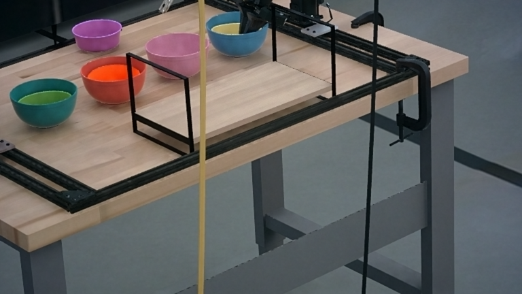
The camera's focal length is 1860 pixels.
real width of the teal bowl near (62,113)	0.14 m
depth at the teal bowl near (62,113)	3.98 m
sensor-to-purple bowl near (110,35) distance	4.37 m
